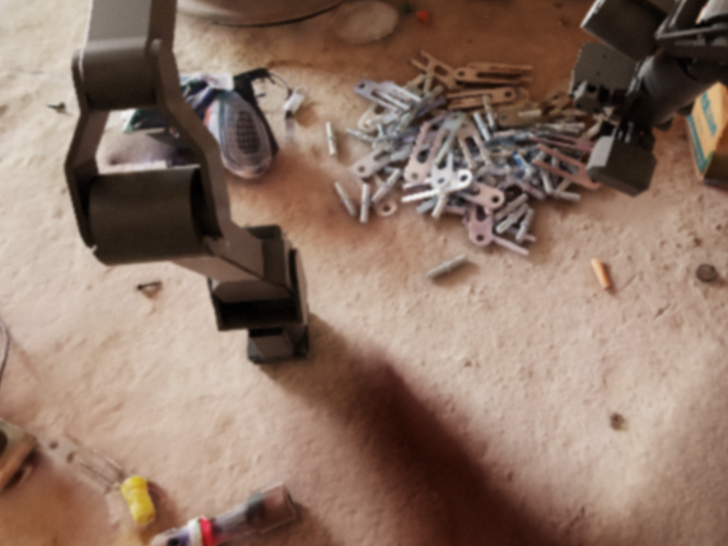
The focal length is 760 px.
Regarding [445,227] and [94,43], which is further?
[445,227]

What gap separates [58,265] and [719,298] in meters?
0.75

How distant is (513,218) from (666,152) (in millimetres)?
216

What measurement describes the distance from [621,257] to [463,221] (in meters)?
0.18

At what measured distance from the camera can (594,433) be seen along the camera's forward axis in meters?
0.75

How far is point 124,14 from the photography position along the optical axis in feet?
1.45

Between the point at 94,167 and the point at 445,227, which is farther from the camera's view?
the point at 445,227

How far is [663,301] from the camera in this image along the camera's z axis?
0.80 metres

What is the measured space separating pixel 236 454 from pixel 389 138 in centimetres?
40.6

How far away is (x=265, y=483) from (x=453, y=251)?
1.057 ft

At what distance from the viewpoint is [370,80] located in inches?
38.57

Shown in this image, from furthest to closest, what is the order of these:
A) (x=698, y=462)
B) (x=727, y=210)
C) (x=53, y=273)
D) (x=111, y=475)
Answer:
(x=53, y=273) > (x=727, y=210) > (x=111, y=475) > (x=698, y=462)

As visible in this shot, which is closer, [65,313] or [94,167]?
[94,167]

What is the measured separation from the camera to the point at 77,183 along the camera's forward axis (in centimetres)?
45.4

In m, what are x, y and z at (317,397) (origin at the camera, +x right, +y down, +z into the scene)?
(-0.048, 0.130, 0.801)

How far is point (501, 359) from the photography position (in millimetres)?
796

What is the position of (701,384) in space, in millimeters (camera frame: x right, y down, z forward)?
(349, 116, 758)

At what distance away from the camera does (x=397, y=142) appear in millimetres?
917

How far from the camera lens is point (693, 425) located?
29.14 inches

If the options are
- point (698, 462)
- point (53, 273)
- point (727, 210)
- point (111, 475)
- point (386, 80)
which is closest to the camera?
point (698, 462)

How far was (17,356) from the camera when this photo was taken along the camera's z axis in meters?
0.86

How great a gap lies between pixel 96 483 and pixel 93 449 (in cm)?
3.5

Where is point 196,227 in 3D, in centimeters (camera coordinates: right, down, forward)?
(-9.8, -2.7, 45.2)
